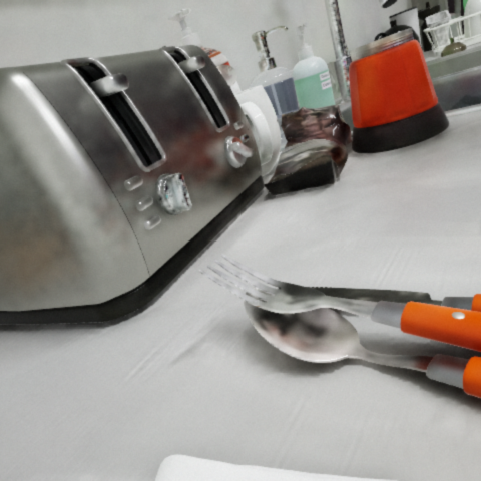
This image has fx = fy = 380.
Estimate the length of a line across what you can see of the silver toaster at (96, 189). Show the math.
Real size ≈ 20.0 cm
Opposite edges: (80, 58), (112, 319)
Apparent size = √((112 − 80)² + (319 − 58)²) = 263 px
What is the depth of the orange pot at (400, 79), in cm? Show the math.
Real size ≈ 10.8 cm
Opposite edges: (371, 55), (404, 147)
Apparent size = √((404 − 371)² + (147 − 55)²) = 98 px
Distance = focal length × real size ÷ apparent size = 380 × 10.8 ÷ 98 = 41.9 cm
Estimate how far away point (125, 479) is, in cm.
15.0
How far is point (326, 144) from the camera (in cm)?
45.6
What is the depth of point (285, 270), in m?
0.264
